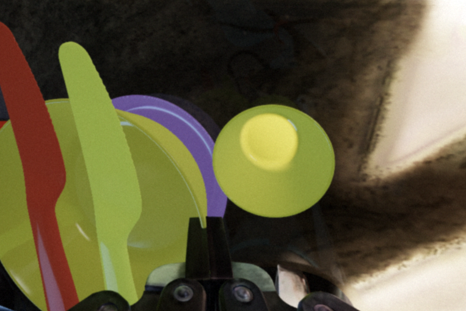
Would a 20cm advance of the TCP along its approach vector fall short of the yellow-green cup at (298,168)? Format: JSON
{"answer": false}
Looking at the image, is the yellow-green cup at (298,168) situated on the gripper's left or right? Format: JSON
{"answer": "right"}
